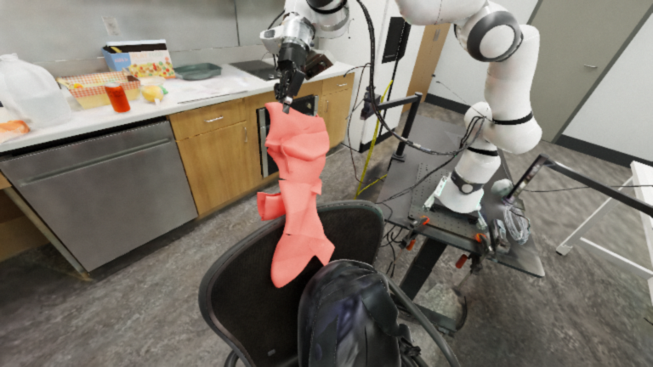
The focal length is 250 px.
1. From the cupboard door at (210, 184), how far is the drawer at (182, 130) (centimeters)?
43.2 cm
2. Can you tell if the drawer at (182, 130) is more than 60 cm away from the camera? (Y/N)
Y
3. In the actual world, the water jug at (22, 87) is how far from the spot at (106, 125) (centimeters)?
25.4 cm
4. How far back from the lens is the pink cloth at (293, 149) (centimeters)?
63.5 cm
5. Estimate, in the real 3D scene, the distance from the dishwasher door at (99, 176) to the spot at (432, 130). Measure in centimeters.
189.7 cm
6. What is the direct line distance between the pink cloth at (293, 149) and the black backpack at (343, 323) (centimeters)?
45.0 cm
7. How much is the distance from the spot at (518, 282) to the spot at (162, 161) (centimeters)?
234.6 cm
